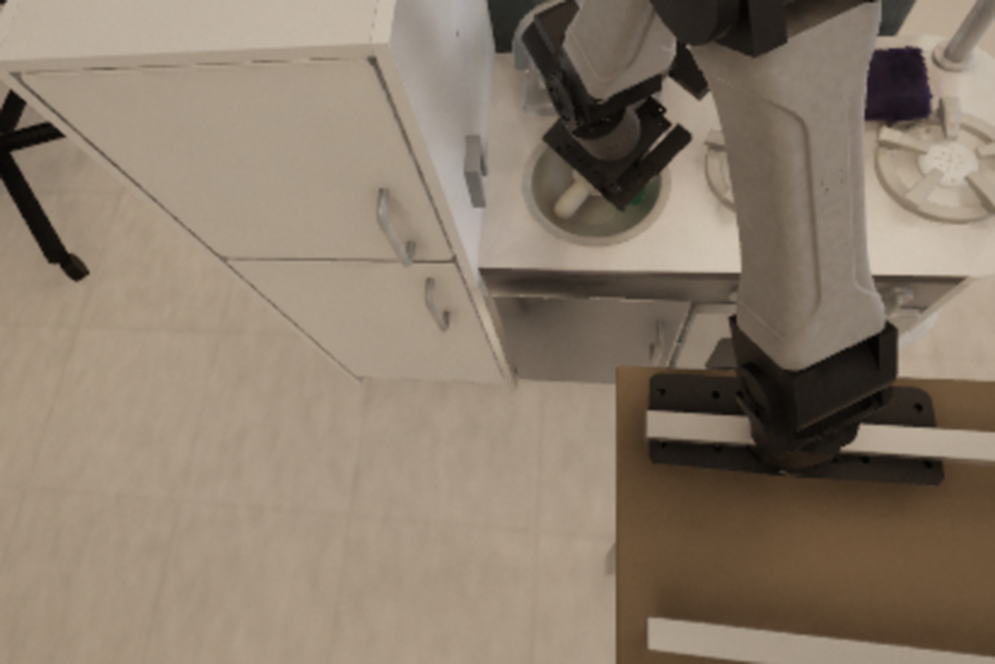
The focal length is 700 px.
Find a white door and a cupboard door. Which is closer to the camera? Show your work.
White door: at (245, 165), depth ~ 57.5 cm
Cupboard door: at (566, 356), depth ~ 100.4 cm
Depths: 57.5 < 100.4
Closer: white door
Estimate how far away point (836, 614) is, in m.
0.498
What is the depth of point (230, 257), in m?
0.771
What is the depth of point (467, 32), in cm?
68.3
